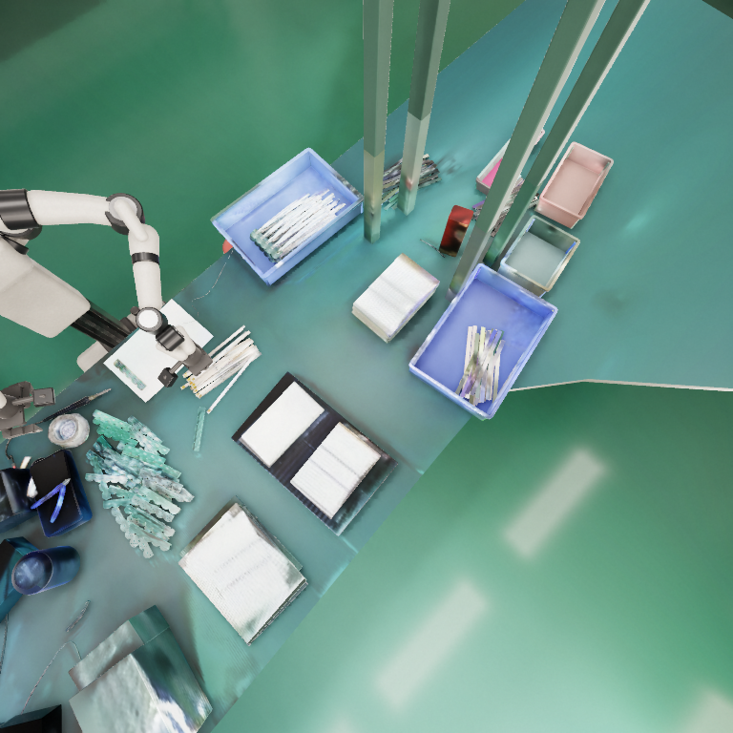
camera depth of the blue crate @ [501, 310]: 4.5 feet.
the pink crate @ [567, 184] depth from viewpoint: 5.0 feet.
spatial distance the pink crate @ [567, 184] to the black tray @ [382, 468]: 4.0 feet.
depth at the dark blue cylinder @ [41, 573]: 3.4 feet.
further back: the red box @ [461, 219] or the spot at pixel [500, 655]: The spot at pixel [500, 655].
